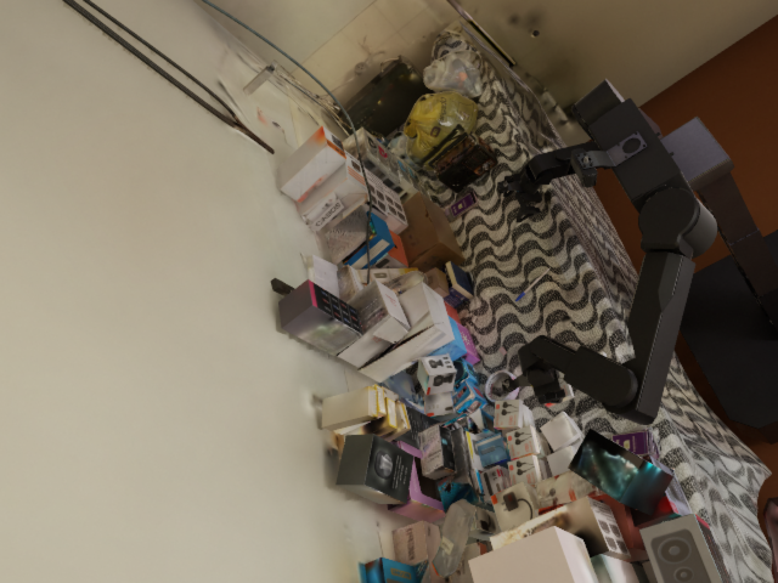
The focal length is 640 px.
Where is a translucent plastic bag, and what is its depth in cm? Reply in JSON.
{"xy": [468, 68], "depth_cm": 235.4}
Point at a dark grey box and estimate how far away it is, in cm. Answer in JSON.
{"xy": [378, 474], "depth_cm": 148.9}
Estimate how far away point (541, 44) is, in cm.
277.9
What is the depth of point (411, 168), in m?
2.467
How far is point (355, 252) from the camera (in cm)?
202.4
